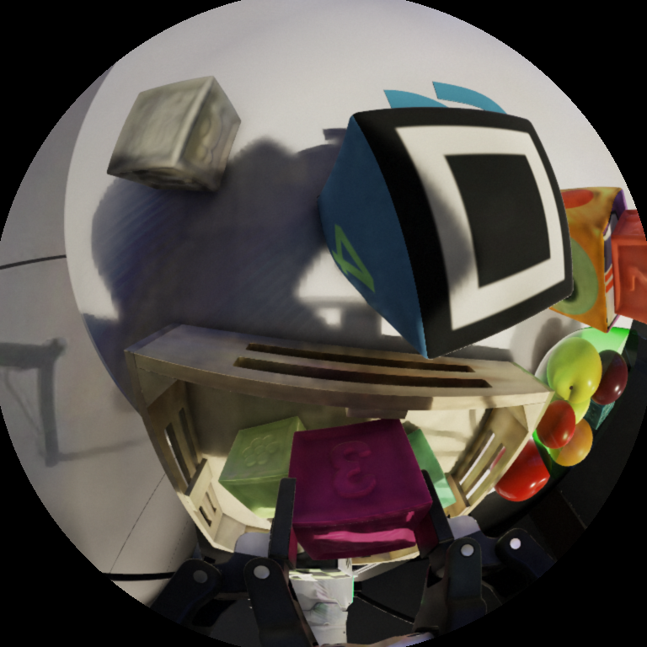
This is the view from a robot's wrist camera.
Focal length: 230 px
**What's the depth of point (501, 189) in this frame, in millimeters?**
Maybe 45 mm.

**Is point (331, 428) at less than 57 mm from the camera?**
No

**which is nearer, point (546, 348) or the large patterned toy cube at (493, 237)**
The large patterned toy cube at (493, 237), by the look of it.

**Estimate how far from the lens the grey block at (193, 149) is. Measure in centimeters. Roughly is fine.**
About 8 cm.

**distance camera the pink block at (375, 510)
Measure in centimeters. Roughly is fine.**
About 6 cm.

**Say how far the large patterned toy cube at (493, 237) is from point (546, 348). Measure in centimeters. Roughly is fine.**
I get 20 cm.

